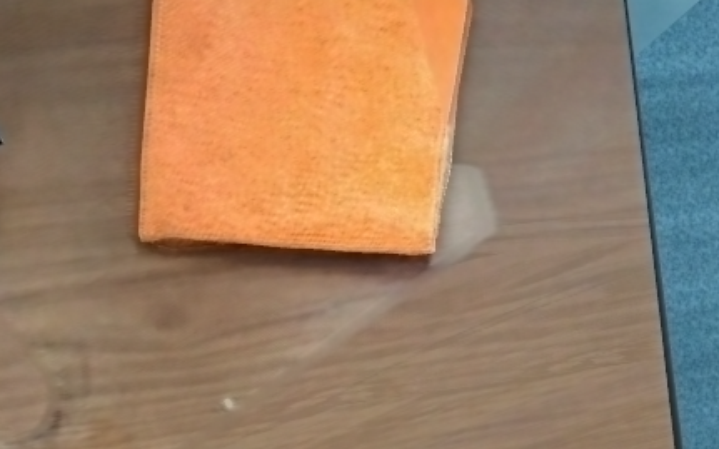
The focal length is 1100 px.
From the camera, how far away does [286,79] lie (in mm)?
577

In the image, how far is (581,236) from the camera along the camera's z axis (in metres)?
0.584

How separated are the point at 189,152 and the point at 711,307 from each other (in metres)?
0.896

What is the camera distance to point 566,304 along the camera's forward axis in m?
0.580

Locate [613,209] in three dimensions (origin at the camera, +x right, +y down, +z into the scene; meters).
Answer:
(0.137, -0.009, 0.587)

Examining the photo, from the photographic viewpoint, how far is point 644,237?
23.07 inches

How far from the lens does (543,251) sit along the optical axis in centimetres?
58.2

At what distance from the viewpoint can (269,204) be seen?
0.569 m

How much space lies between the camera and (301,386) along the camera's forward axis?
0.568 metres

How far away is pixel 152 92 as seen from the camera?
572mm

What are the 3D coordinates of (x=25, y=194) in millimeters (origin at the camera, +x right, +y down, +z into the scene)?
(-157, -13, 571)

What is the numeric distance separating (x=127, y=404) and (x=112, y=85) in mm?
157

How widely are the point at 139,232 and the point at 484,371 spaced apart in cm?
18.5
